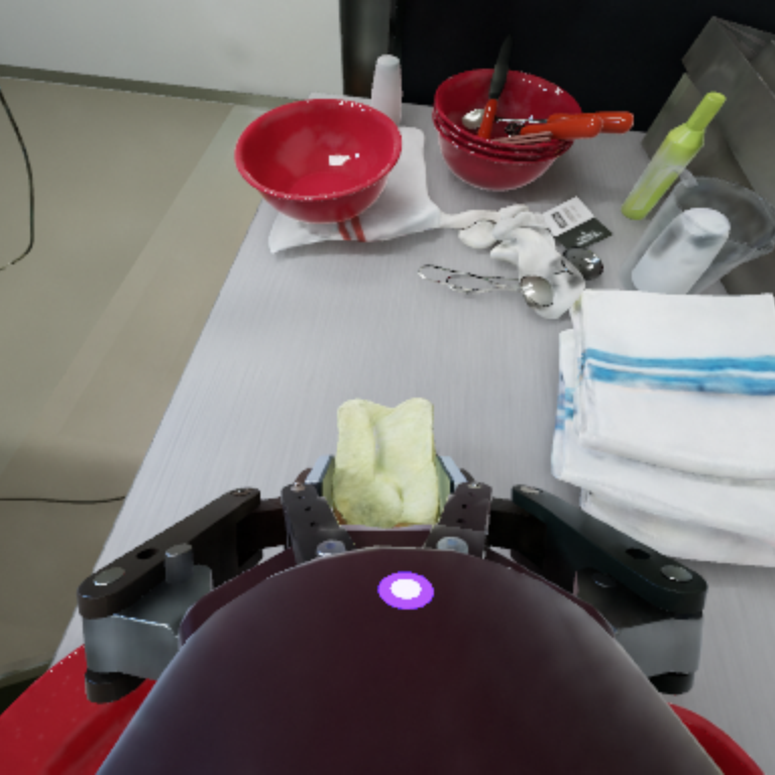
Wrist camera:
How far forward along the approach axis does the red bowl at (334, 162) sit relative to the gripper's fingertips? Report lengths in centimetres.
28.5 centimetres
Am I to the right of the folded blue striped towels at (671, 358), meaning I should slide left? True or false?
false
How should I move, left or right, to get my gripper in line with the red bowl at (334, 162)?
left
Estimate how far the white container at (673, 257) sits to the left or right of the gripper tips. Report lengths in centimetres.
25.3 centimetres to the right
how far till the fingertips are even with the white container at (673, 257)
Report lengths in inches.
6.1 inches
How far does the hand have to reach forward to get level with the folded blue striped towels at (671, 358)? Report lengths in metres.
0.105 metres
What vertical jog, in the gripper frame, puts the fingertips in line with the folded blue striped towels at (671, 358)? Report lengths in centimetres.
5.2 centimetres up
